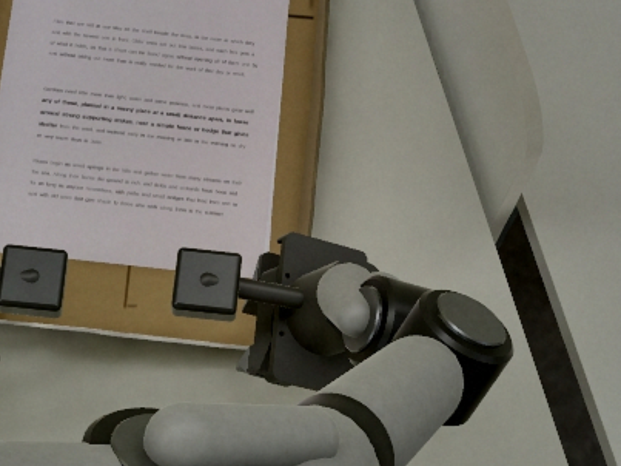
far object the white paper at (82,156) vs the spot at pixel (424,392) - The white paper at (82,156).
range to the spot at pixel (250,360) - 1.2 meters.
the spot at pixel (563,264) distance from viewpoint - 1.4 meters.
